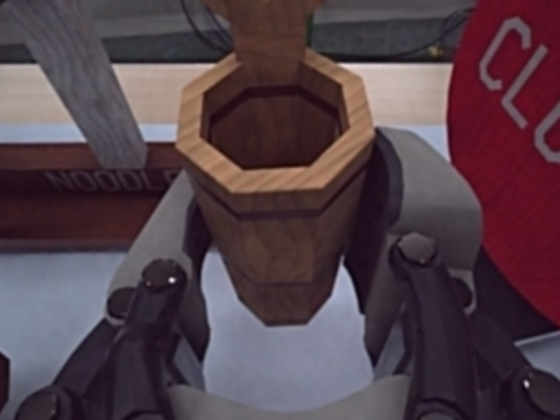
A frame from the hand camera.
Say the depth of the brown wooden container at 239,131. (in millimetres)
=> 109 mm
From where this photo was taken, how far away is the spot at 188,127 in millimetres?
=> 83 mm
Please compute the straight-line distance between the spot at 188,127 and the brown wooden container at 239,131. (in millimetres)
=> 28 mm
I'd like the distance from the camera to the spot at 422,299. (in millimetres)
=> 71 mm
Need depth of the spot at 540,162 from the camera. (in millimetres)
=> 171 mm
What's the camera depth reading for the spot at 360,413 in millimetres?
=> 65 mm
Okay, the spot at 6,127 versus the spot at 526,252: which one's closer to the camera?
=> the spot at 526,252
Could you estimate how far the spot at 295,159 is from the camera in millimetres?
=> 128 mm
